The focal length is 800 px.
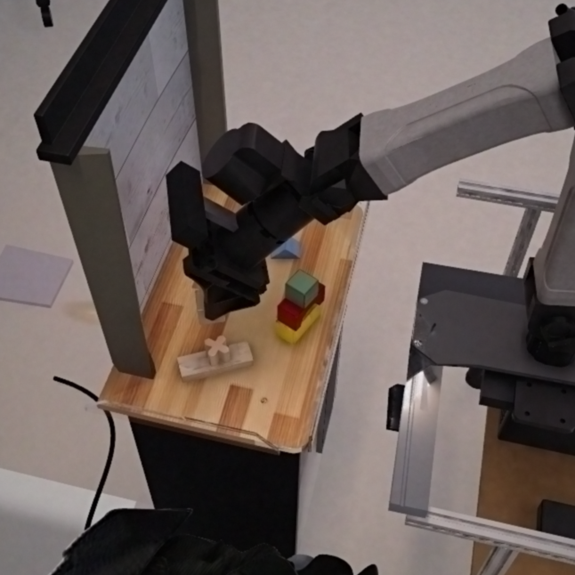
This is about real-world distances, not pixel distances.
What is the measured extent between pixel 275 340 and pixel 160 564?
30.9 centimetres

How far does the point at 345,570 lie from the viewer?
86.8 cm

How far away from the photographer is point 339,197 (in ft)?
2.448

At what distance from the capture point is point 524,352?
0.961 metres

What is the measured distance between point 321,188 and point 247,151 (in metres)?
0.077

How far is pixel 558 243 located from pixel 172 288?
0.493 m

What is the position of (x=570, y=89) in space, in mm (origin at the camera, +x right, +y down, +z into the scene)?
(219, -153, 623)

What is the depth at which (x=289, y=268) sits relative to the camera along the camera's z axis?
107.3 centimetres

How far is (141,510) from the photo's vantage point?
0.849 metres

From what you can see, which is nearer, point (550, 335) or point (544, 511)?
point (550, 335)

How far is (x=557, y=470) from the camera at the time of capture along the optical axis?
4.235 ft

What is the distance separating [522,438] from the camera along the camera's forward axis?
129.8cm

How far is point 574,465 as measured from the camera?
1296 mm

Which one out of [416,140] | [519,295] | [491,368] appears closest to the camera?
[416,140]

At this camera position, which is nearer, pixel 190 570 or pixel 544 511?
pixel 190 570

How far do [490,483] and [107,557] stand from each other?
68.9 centimetres

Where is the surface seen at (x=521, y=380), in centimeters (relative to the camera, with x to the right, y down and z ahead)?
(27.8, 11.1, 95.7)
